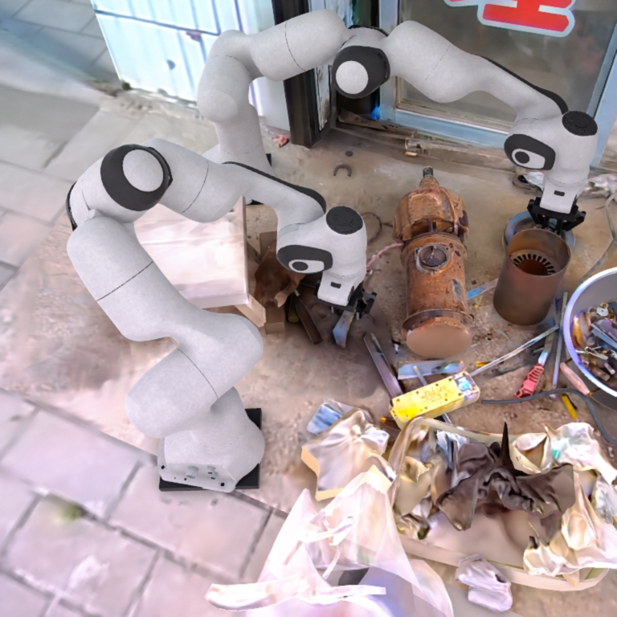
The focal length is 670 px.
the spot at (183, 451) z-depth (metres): 1.30
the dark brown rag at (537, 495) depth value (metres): 1.12
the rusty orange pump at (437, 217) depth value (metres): 1.51
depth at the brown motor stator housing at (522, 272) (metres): 1.37
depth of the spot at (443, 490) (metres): 1.26
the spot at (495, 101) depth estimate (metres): 1.83
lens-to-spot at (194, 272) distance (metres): 1.38
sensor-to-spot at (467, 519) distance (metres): 1.14
